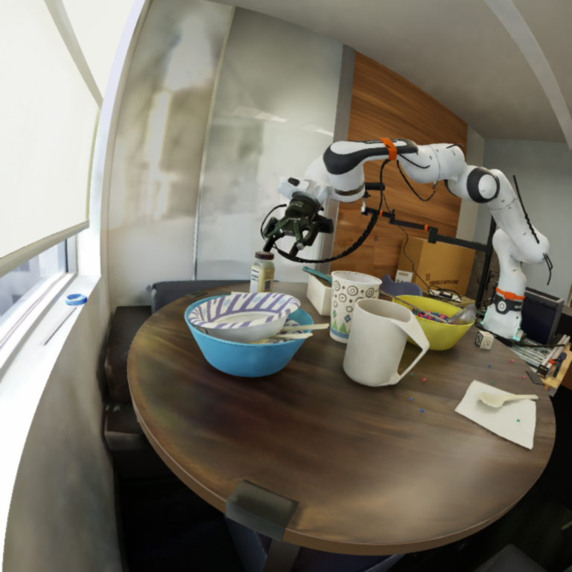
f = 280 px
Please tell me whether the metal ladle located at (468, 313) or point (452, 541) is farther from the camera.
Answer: the metal ladle located at (468, 313)
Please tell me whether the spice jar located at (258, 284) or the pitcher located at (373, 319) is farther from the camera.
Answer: the spice jar
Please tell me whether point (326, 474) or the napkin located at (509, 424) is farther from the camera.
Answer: the napkin located at (509, 424)
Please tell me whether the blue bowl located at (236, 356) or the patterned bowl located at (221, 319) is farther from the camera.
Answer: the patterned bowl
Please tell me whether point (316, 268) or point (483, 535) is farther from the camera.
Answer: point (316, 268)
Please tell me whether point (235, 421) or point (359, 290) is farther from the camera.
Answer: point (359, 290)
